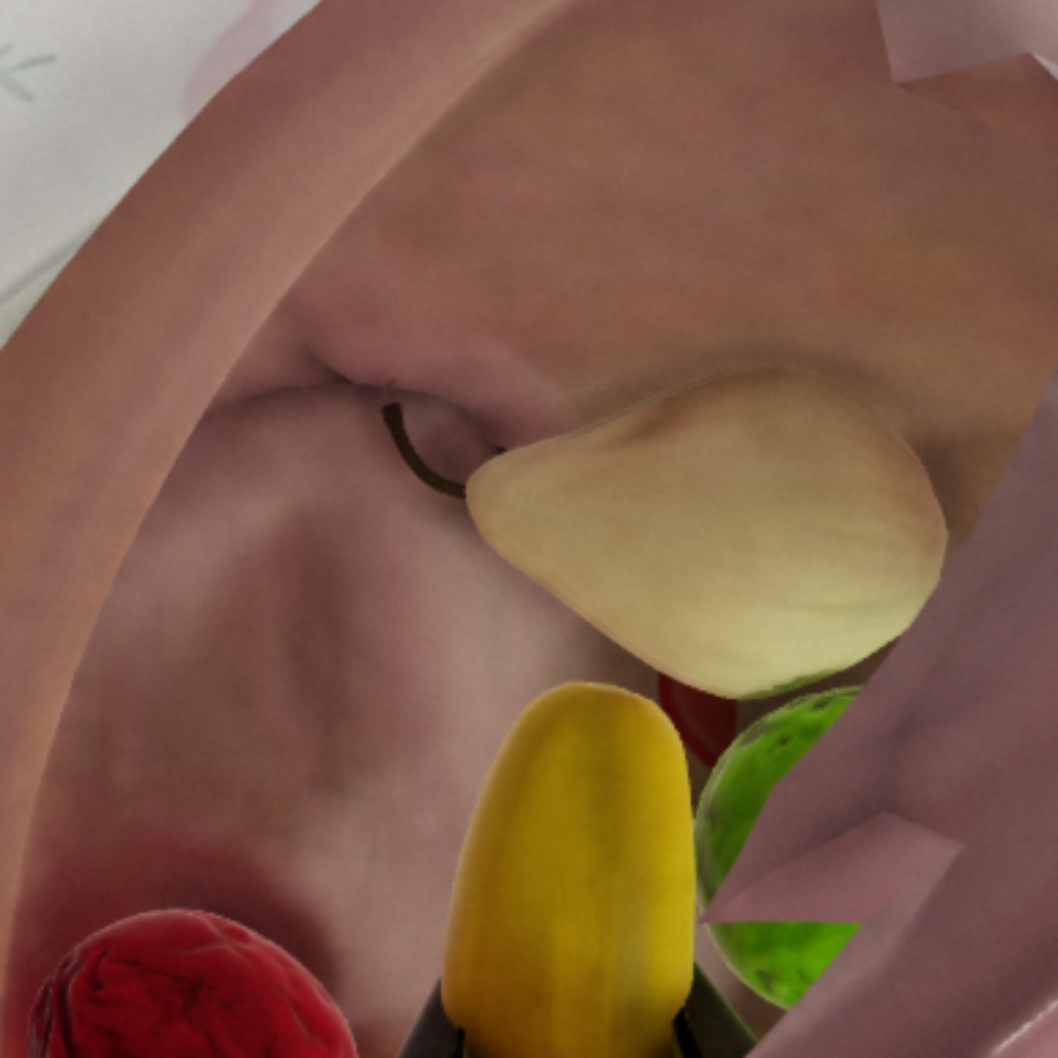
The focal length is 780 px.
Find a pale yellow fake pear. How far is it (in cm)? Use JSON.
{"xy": [766, 464], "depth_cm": 12.2}
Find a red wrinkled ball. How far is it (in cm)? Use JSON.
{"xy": [143, 1034], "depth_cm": 9.2}
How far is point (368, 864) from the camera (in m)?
0.16
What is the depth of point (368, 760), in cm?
16.0
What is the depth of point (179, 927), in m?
0.12
